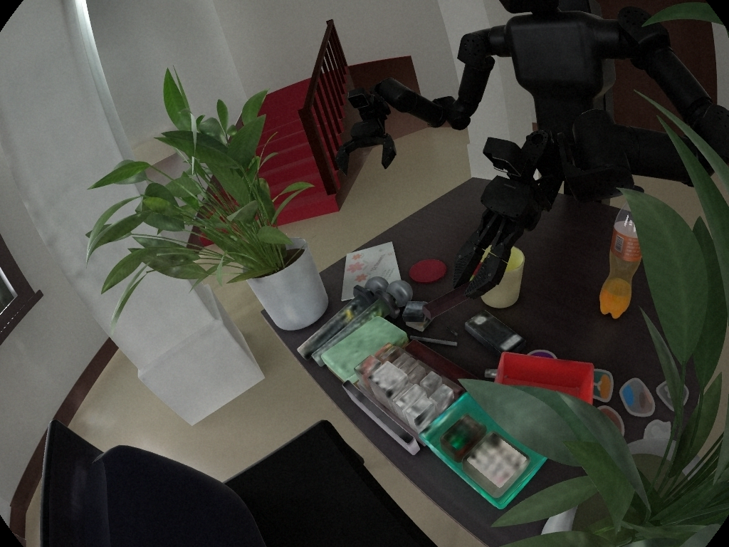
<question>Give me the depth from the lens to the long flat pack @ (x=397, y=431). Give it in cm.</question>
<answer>36.0</answer>
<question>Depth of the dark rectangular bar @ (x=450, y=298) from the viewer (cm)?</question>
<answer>42.9</answer>
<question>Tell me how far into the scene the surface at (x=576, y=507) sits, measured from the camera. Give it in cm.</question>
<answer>14.1</answer>
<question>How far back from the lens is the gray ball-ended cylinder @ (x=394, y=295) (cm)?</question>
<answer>59.6</answer>
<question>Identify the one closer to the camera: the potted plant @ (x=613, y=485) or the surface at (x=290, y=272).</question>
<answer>potted plant @ (x=613, y=485)</answer>
